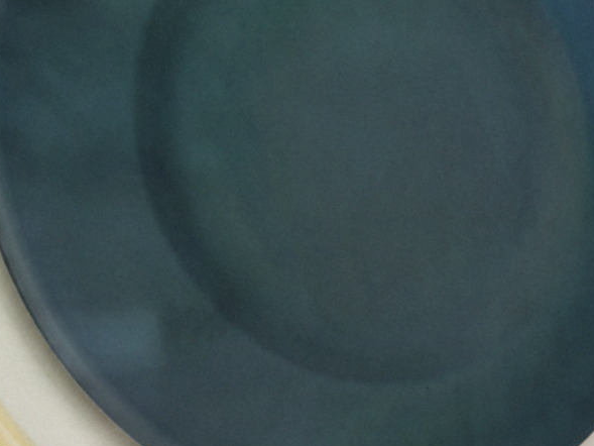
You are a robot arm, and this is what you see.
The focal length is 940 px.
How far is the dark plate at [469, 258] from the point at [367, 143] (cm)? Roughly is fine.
Approximately 5 cm.
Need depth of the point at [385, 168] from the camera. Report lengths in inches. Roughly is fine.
Looks like 11 in.
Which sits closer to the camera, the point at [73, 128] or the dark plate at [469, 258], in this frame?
I'd say the point at [73, 128].
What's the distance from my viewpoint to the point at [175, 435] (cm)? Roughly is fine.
The depth is 23 cm.
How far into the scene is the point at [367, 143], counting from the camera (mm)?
Estimated at 278 mm.
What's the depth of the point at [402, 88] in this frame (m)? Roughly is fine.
I'd say 0.28 m.
